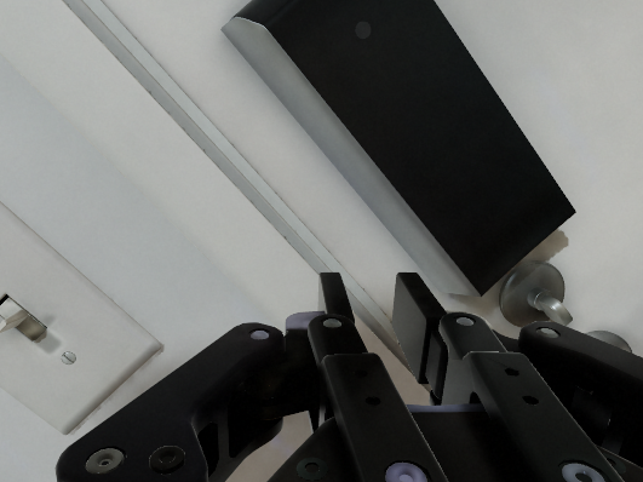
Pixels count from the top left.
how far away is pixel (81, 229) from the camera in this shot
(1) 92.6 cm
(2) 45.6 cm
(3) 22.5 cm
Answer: (3)
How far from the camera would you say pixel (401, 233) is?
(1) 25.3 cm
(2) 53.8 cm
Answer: (1)
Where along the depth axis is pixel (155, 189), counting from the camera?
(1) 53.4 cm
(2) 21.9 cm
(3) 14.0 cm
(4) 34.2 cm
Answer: (2)
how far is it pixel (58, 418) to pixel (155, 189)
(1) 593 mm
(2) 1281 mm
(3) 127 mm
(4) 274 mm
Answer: (3)
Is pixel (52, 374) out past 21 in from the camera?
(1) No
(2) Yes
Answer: (1)
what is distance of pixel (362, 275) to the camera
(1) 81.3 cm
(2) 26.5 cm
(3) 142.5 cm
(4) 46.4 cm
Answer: (2)
